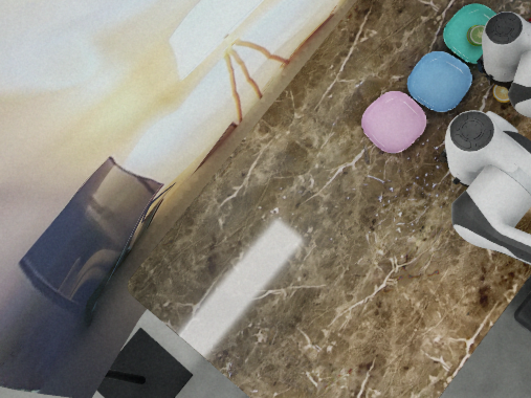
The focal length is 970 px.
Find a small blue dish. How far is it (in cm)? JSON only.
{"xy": [433, 89], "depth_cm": 221.0}
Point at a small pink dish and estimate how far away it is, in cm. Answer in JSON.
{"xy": [403, 114], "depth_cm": 220.3}
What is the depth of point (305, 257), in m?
2.145
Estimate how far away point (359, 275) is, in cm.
211.3
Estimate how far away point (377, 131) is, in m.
2.201
